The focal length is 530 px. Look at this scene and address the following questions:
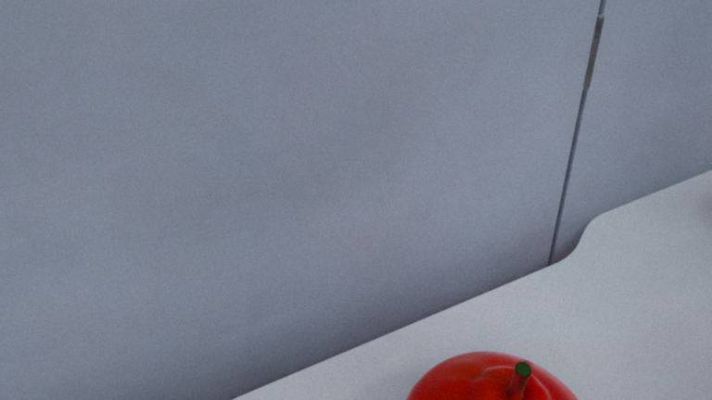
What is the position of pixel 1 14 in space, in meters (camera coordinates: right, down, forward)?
(-0.121, -0.063, 0.180)

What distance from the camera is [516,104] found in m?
0.302

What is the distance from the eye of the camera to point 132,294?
265mm

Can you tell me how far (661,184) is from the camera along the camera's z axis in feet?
1.356

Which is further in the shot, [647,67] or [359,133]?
[647,67]

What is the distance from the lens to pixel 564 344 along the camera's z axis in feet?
1.024

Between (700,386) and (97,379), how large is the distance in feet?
1.070

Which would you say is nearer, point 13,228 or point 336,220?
point 13,228

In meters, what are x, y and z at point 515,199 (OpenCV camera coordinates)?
(0.106, 0.000, 0.349)

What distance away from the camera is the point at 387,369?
1.011 feet

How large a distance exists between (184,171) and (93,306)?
0.281 feet

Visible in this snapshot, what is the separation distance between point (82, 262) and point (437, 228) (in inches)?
7.81

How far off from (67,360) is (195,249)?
0.291 feet

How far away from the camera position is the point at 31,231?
0.741 ft

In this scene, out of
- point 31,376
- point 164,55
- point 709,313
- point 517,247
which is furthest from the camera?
point 517,247

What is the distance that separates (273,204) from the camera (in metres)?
0.270

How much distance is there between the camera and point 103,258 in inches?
9.72

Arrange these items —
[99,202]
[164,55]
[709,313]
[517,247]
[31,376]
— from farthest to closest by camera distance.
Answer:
[517,247]
[709,313]
[31,376]
[99,202]
[164,55]

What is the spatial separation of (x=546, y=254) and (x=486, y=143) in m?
0.136

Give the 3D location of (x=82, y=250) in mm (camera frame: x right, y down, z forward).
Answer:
(-124, 23, 240)

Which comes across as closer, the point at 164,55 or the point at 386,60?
the point at 164,55

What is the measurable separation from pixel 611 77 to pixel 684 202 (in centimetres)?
14.6

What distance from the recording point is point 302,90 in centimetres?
24.1
